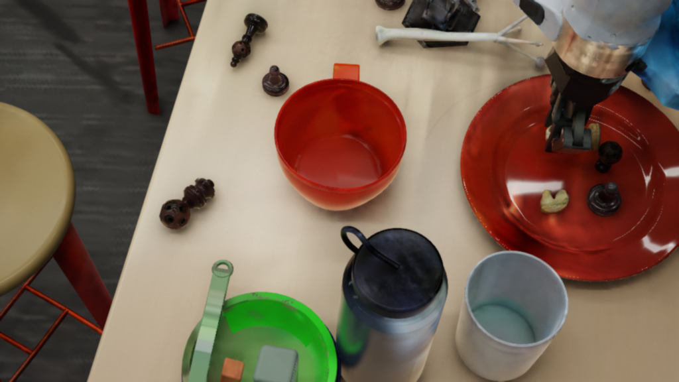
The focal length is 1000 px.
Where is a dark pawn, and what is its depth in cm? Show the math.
Location: (608, 201)
Edges: (598, 183), (609, 216)
Span in pixels = √((609 - 598)² + (216 - 183)²) = 35 px
Real span ≈ 3.7 cm
Distance from the camera = focal length · real span / span in pixels = 1000 · 3.7 / 35 = 105.7 cm
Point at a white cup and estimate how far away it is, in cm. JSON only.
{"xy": [521, 300], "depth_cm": 99.4}
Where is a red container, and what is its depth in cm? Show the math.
Location: (348, 129)
Edges: (299, 88), (381, 192)
Span in pixels = √((381 - 299)² + (192 - 88)²) = 132 px
Real span ≈ 14.2 cm
Distance from the camera = focal length · real span / span in pixels = 1000 · 14.2 / 132 = 107.6 cm
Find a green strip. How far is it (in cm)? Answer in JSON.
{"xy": [210, 331], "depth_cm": 93.0}
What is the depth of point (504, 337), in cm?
100.6
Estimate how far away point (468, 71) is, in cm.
116.5
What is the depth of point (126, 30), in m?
2.403
